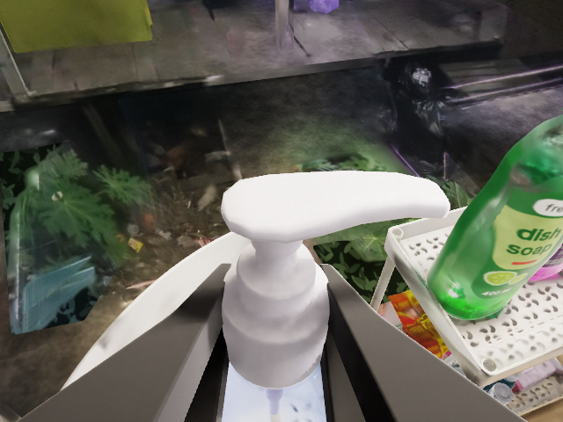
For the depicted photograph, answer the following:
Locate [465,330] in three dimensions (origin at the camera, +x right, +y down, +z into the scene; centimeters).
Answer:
(17.7, 11.5, 40.3)

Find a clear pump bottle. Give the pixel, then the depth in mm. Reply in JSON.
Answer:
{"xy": [259, 321], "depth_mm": 91}

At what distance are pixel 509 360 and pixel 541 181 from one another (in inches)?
7.41

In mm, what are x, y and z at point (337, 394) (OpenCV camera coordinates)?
(13, 42, 97)

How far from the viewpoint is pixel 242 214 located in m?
0.073

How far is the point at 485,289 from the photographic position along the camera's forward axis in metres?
0.361

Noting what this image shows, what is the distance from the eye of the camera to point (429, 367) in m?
0.063

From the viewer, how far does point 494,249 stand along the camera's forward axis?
1.082 ft

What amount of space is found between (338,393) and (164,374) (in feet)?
0.168

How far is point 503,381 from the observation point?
555mm

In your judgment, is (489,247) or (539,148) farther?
(489,247)

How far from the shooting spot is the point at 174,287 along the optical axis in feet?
1.193

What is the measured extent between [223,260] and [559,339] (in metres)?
0.327

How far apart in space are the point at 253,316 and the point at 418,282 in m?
0.360

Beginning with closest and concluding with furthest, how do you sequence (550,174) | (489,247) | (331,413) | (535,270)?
(331,413)
(550,174)
(489,247)
(535,270)

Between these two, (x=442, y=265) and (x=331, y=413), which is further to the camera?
(x=442, y=265)

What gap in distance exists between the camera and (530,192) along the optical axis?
0.951 ft

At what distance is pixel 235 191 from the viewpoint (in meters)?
0.077
